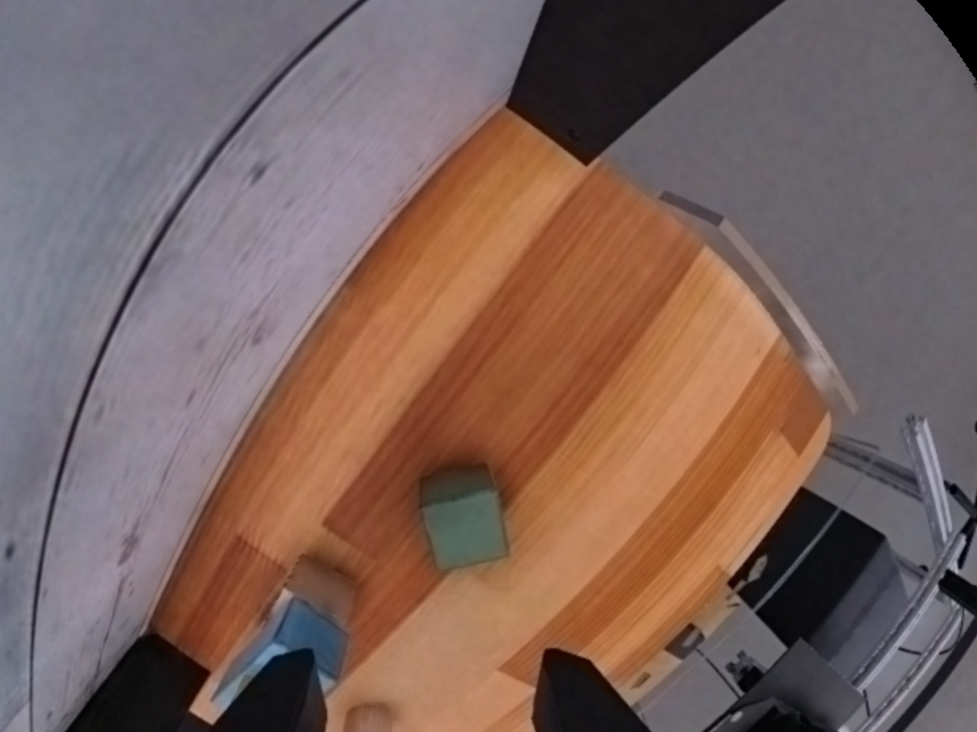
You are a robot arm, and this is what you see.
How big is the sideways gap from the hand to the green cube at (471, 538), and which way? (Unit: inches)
Right 0.6 in.

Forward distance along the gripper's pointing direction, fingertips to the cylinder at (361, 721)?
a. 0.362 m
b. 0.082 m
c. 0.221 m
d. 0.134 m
b. 0.082 m

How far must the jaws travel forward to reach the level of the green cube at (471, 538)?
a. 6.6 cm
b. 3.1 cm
a. 6.6 cm

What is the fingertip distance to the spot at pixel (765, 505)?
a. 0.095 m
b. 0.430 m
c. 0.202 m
c. 0.202 m

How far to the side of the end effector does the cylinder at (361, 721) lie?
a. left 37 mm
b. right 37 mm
a. left 37 mm

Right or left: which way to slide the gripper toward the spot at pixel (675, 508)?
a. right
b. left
a. right

